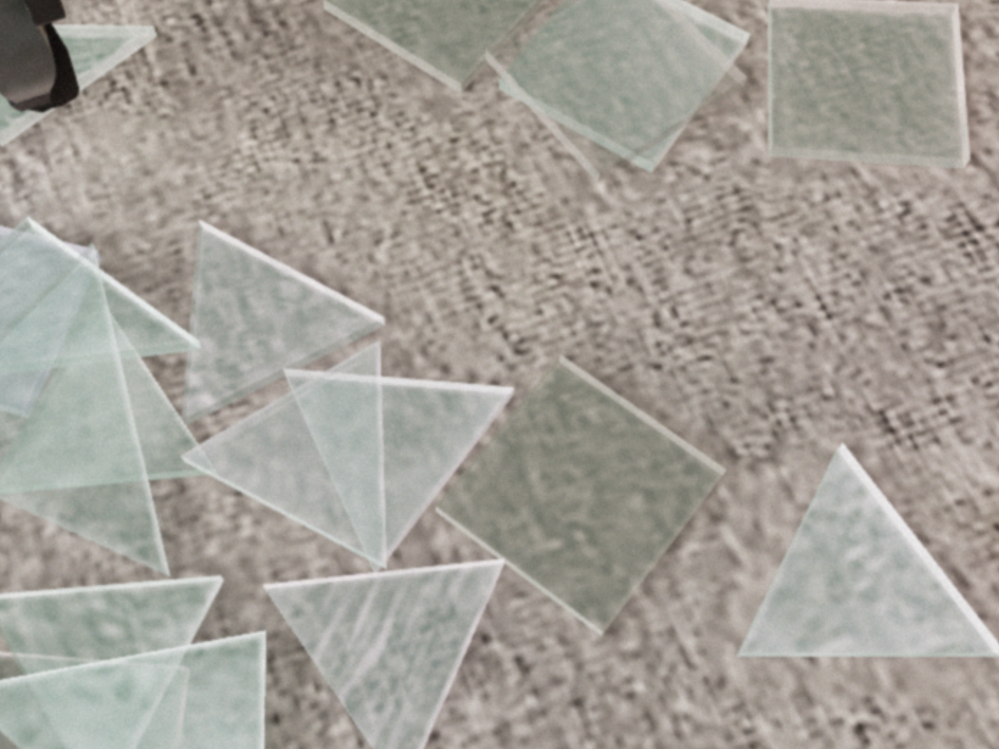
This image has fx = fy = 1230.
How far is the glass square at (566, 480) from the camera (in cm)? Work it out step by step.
True size ≈ 4.9 cm
Edges: (498, 428), (663, 553)
Size in the image = √((663 - 498)² + (553 - 428)²) = 207 px
Depth = focal length × true size / size in the image = 1230 × 4.9 / 207 = 29.1 cm
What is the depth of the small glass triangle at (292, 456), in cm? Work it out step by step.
True size ≈ 4.9 cm
Edges: (184, 460), (383, 454)
Size in the image = √((383 - 184)² + (460 - 454)²) = 199 px
Depth = focal length × true size / size in the image = 1230 × 4.9 / 199 = 30.3 cm
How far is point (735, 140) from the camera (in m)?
0.33
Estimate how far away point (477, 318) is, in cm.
31.8
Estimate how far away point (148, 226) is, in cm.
33.6
